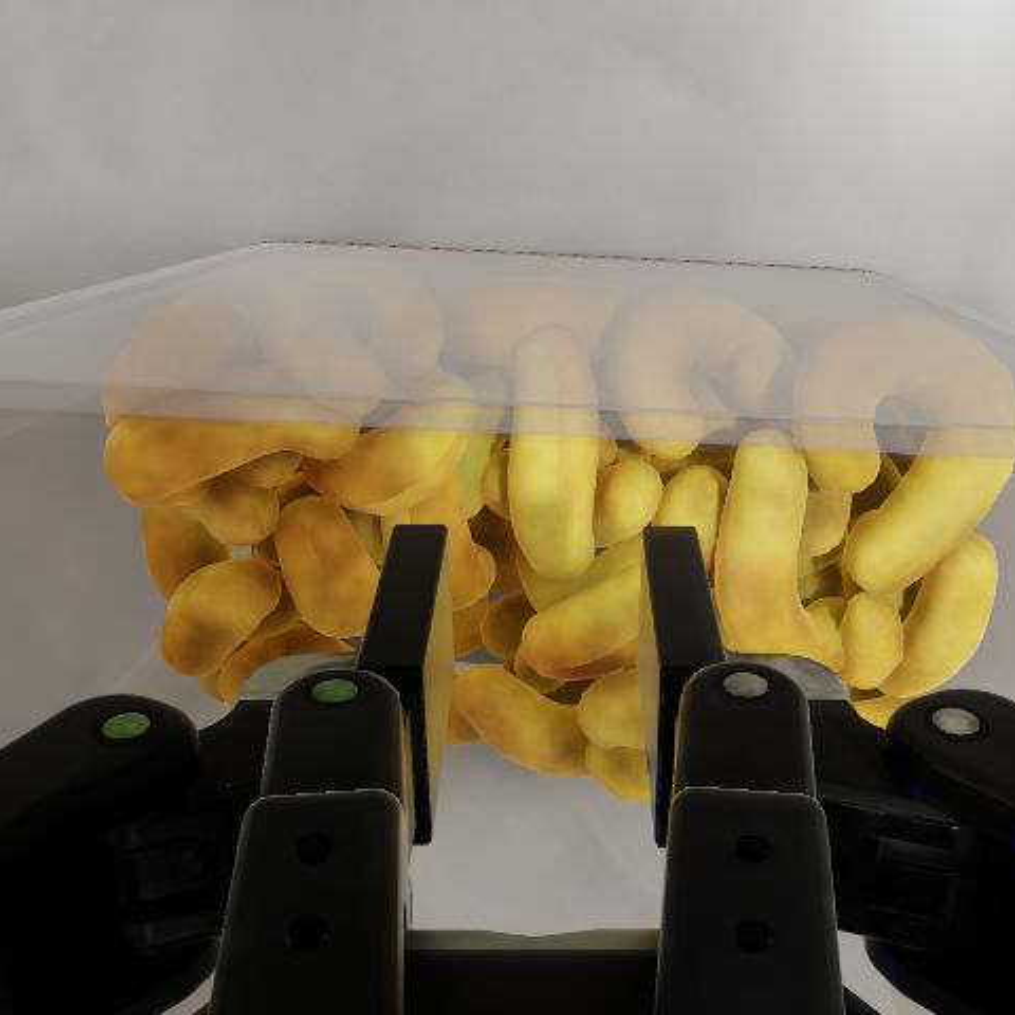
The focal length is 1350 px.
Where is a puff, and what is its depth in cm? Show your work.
Location: (567, 540)
Edges: (509, 509), (592, 512)
Apparent size = √((592 − 509)² + (512 − 509)²) = 83 px
Actual size ≈ 1.3 cm
Distance from the camera = focal length × actual size ÷ apparent size = 1350 × 1.3 ÷ 83 = 21.1 cm
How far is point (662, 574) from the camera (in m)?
0.155
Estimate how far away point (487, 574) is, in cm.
23.4
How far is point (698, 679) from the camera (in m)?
0.128
